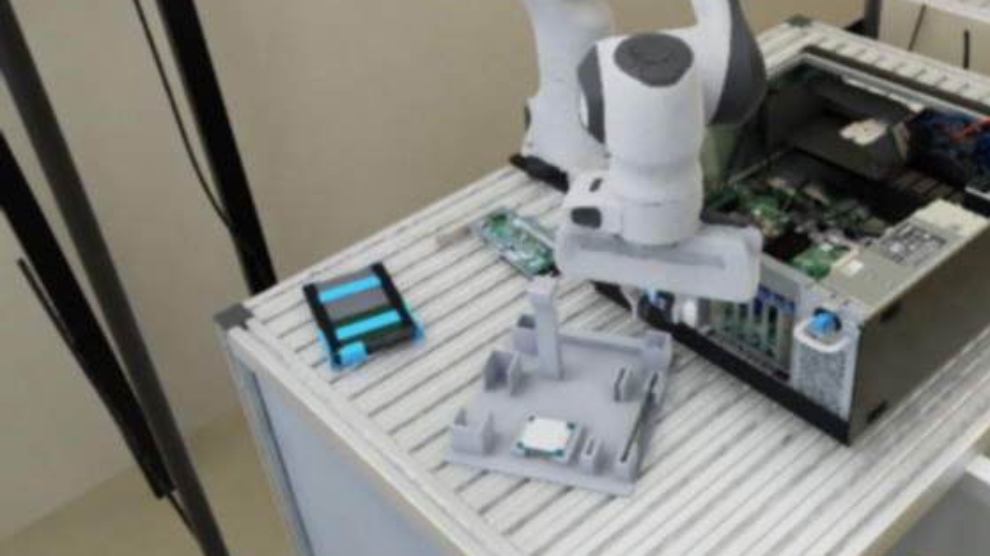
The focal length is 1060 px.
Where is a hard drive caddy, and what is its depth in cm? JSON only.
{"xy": [351, 319], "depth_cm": 131.0}
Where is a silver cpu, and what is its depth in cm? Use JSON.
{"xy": [555, 432], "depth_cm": 113.5}
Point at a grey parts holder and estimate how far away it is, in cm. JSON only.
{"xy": [548, 360], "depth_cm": 120.2}
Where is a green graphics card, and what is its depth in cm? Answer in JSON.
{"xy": [526, 238], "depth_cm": 143.4}
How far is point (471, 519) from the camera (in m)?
1.070
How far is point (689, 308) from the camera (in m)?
1.235
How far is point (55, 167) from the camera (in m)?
0.721
